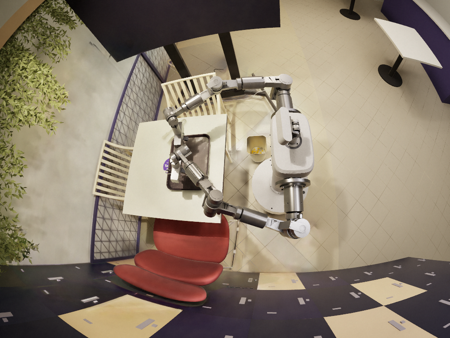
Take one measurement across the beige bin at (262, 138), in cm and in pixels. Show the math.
Physical span ≈ 20.2 cm
Edges: (246, 148), (267, 148)
Span in pixels = 267 − 246 = 21 px
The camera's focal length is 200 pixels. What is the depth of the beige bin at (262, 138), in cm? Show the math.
Depth = focal length × physical span ÷ span in pixels = 200 × 20.2 ÷ 21 = 192.4 cm
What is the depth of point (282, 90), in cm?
104.5
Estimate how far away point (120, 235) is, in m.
1.775
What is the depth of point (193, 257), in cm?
147.1
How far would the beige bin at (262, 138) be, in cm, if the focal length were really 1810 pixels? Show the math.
Depth = focal length × physical span ÷ span in pixels = 1810 × 20.2 ÷ 21 = 1741.0 cm
